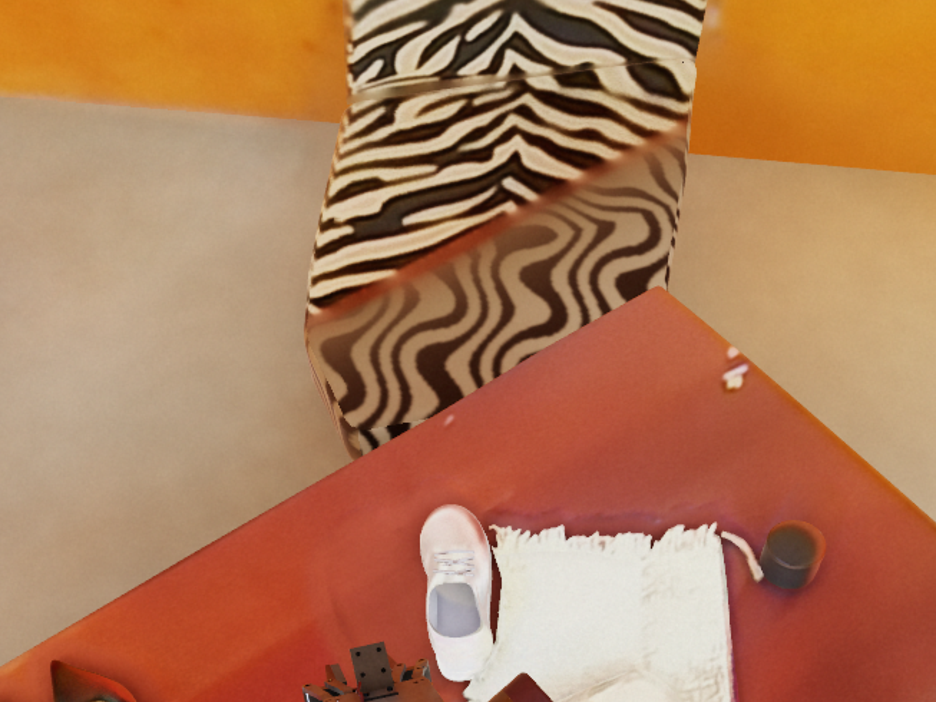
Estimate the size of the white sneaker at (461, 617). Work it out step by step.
Real size ≈ 17.8 cm
Edges: (451, 504), (467, 680)
Size in pixels = √((467 - 451)² + (680 - 504)²) = 177 px
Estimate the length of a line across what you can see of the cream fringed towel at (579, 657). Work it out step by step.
Real size ≈ 22.2 cm
Edges: (490, 659), (733, 655)
Size in pixels = √((733 - 490)² + (659 - 655)²) = 243 px
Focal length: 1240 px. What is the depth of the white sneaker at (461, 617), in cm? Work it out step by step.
Distance from the camera = focal length · real size / size in pixels = 1240 · 17.8 / 177 = 124.7 cm
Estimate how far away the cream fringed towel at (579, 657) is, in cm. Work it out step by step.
Distance from the camera = focal length · real size / size in pixels = 1240 · 22.2 / 243 = 113.3 cm
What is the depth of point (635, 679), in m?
1.111
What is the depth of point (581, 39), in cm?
200.9
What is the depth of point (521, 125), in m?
1.961
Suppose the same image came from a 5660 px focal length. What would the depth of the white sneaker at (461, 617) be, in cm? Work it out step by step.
Distance from the camera = focal length · real size / size in pixels = 5660 · 17.8 / 177 = 569.2 cm
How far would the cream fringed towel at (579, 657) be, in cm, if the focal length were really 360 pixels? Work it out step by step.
Distance from the camera = focal length · real size / size in pixels = 360 · 22.2 / 243 = 32.9 cm
